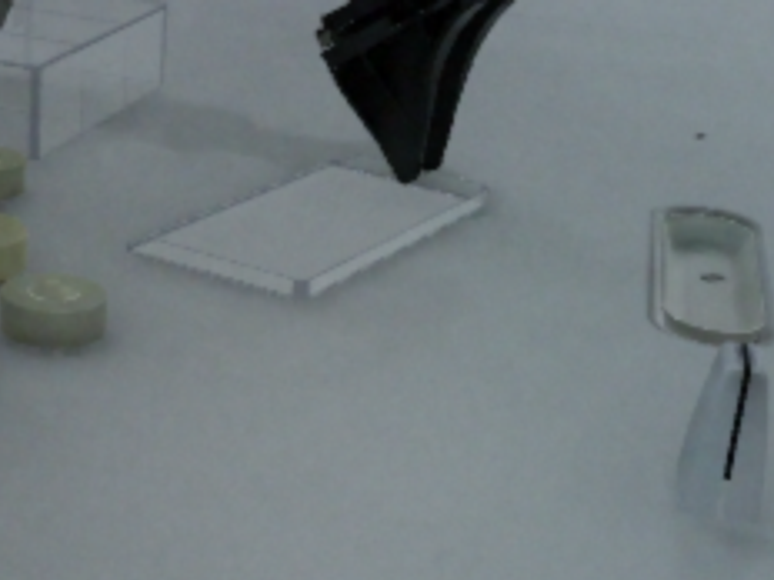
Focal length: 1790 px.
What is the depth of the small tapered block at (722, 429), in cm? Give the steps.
True size ≈ 6.7 cm
Endpoints: (722, 344), (722, 519)
Size in the image = 519 - 344 = 175 px
Distance = focal length * true size / size in the image = 1790 * 6.7 / 175 = 68.5 cm
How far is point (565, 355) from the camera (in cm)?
82.6
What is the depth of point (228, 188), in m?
1.00
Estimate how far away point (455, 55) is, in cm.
101.5
